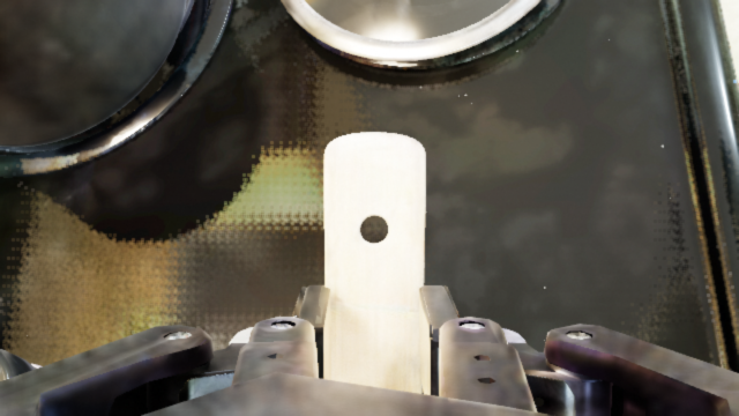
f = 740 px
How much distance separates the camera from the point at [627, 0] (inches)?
Approximately 15.5in
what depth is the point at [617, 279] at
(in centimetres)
Approximately 33.8cm
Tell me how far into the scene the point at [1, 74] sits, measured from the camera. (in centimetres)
Approximately 34.9cm
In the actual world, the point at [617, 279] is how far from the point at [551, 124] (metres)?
Approximately 0.087m
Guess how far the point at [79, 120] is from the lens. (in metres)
Approximately 0.398m
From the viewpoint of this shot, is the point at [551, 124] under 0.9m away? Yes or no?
Yes
